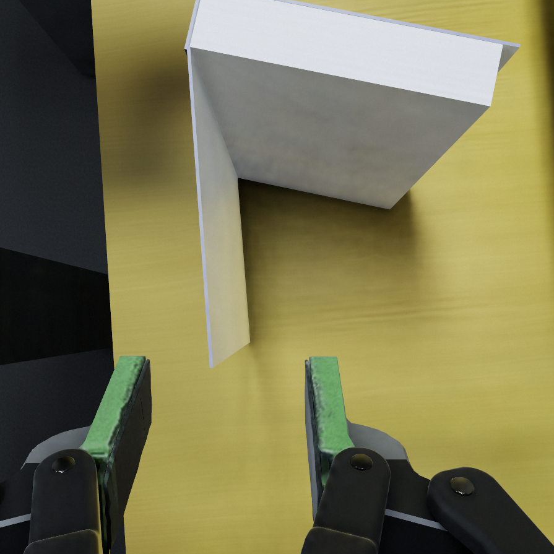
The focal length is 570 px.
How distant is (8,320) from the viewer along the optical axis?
2.212 feet

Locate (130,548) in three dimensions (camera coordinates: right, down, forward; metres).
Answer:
(-0.134, 0.248, 0.516)

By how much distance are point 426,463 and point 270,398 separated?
0.153 m

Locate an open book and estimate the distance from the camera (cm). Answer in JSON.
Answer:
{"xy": [301, 70], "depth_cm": 27.5}

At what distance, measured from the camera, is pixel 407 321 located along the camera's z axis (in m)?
0.527

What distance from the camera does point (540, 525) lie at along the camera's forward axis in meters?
0.511

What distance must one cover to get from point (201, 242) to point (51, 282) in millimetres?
599

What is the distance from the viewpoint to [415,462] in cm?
51.7

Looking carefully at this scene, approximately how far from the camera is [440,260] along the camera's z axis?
20.88 inches

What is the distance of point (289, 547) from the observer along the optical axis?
0.514 metres

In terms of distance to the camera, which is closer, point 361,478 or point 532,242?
point 361,478

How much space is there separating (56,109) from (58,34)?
0.228m

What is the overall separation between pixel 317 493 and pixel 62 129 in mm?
1346

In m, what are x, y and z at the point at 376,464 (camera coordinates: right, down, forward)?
(0.020, 0.038, 0.115)

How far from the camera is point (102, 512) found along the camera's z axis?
117 mm

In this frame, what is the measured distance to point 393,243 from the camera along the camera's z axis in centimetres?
53.2

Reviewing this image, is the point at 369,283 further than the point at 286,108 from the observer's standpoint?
Yes

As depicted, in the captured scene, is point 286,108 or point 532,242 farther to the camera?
point 532,242
